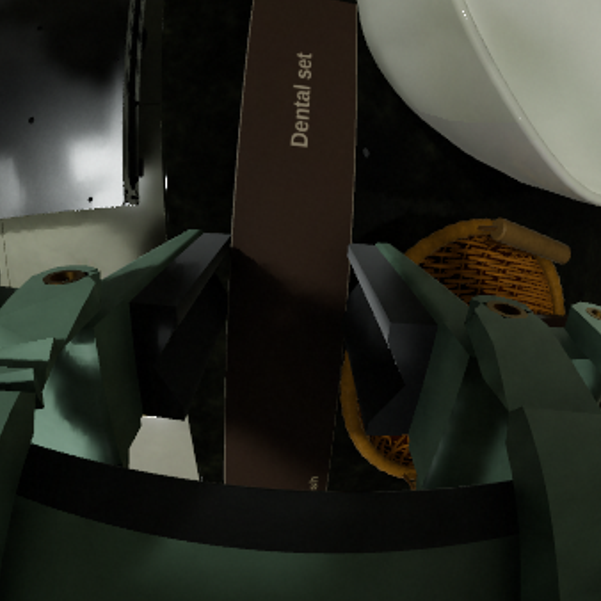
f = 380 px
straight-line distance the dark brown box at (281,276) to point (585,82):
35 centimeters
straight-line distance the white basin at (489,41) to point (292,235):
25 centimeters
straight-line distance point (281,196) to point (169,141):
16 centimeters
